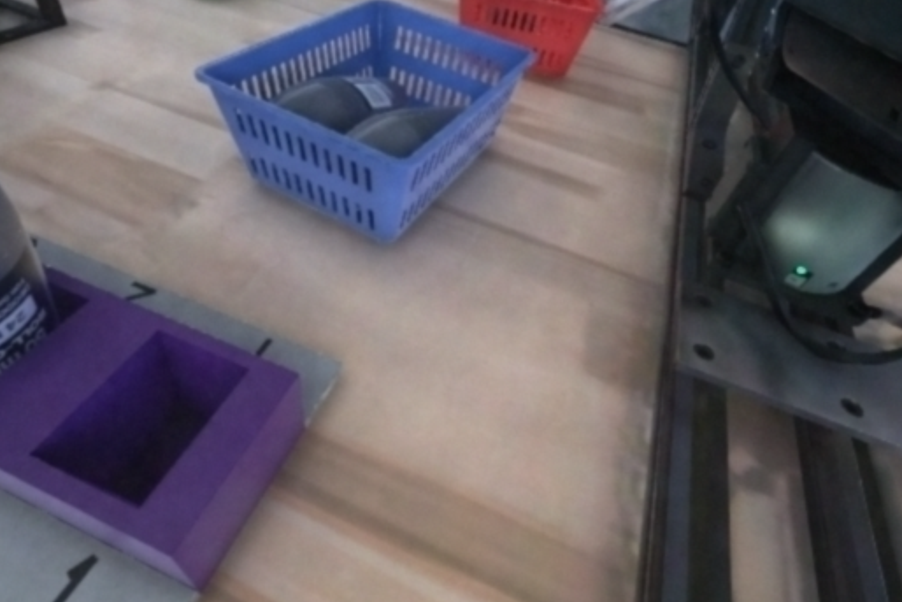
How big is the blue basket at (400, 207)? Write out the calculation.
Real span: about 12.7 cm
Edges: (254, 45), (476, 156)
Span in the image = sqrt((476 - 254)^2 + (156 - 45)^2) = 248 px
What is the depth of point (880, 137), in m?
0.182
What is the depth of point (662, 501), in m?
0.161
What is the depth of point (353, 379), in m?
0.194
